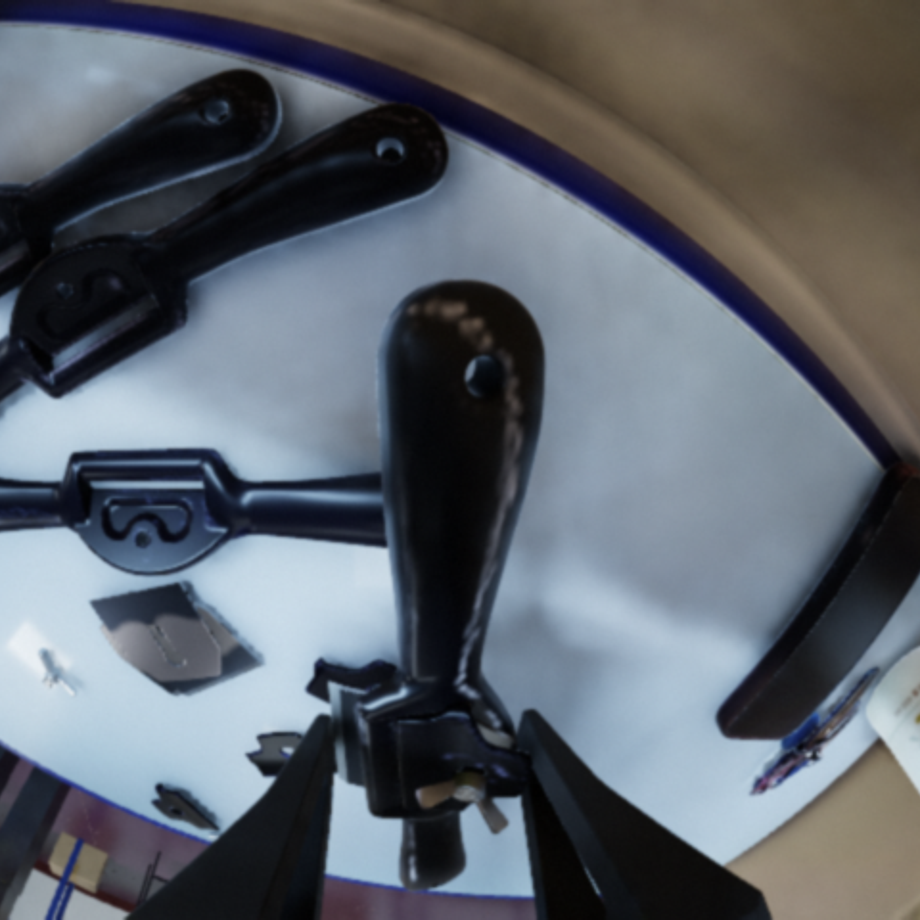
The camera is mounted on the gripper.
Query: How far is the white milk bottle at (896, 702) displaced vertically from the end effector's aim, in the end effector frame?
a: up 10.3 cm
b: down 10.3 cm
Result: b
Query: To get my fingers lined up with the white milk bottle at (896, 702), which way and how far do I move sideways?
a: right 31.1 cm
b: left 31.1 cm
Result: a
Query: How far ahead, along the approach direction, is the metal blade at (119, 608) from the gripper fingers?
a: 2.7 cm
b: 1.7 cm
c: 7.3 cm
d: 4.5 cm
Result: d
Query: Is the metal blade at (119, 608) located at the right of the gripper, in this picture?
a: Yes
b: No
Result: b
Query: would 3.4 cm of forward travel leave the gripper short of the white milk bottle at (896, 702)
a: Yes
b: No
Result: b
